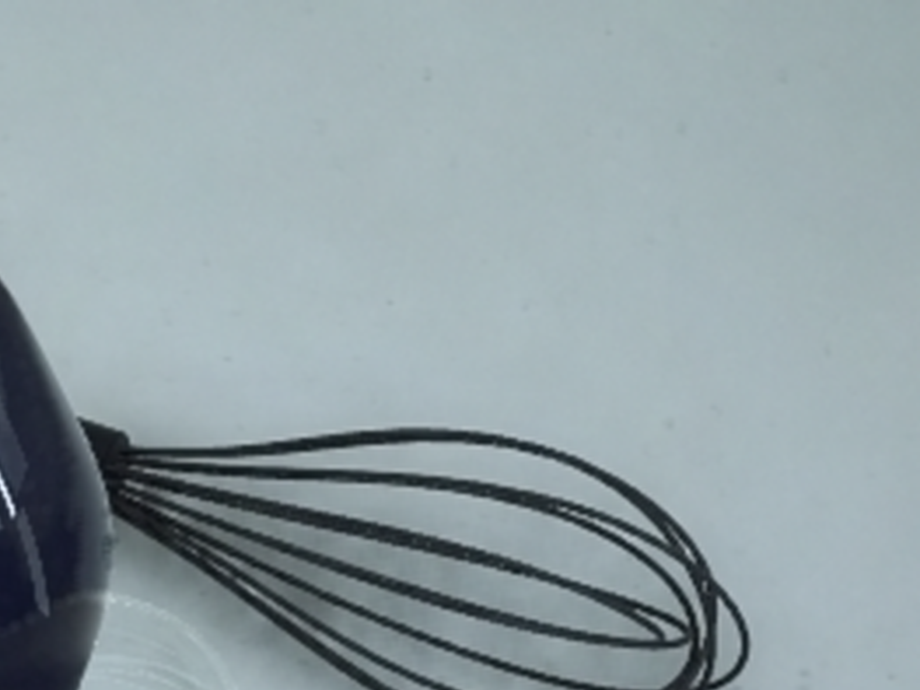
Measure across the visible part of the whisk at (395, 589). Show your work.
Real size ~ 5.7 cm
Edges: (363, 686), (448, 431)
Size in the image = sqrt((448 - 363)**2 + (686 - 431)**2) = 269 px
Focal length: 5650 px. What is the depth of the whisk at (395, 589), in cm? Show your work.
Distance from the camera = focal length * real size / size in the image = 5650 * 5.7 / 269 = 119.7 cm
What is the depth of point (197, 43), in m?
1.337
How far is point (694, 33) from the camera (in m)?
1.335
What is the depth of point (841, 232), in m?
1.300
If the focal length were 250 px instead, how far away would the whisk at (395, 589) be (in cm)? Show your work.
Distance from the camera = focal length * real size / size in the image = 250 * 5.7 / 269 = 5.3 cm
